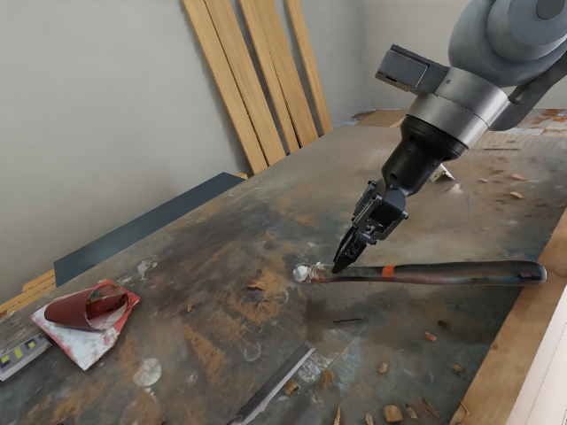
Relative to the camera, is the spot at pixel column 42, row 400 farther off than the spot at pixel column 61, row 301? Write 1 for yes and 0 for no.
0

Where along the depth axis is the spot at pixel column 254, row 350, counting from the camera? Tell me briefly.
Roughly 0.390 meters.

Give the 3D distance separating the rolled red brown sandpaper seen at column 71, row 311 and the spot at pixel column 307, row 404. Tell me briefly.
About 0.427 meters, straight-line.

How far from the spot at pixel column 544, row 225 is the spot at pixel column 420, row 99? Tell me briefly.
Just about 0.360 meters.

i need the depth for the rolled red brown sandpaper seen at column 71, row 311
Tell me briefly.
That's 0.472 meters.

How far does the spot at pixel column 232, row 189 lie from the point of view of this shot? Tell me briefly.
It's 0.869 meters away.

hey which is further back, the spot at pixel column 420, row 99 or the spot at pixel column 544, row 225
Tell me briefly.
The spot at pixel column 544, row 225 is farther.

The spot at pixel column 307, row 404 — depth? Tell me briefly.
That's 0.317 meters.

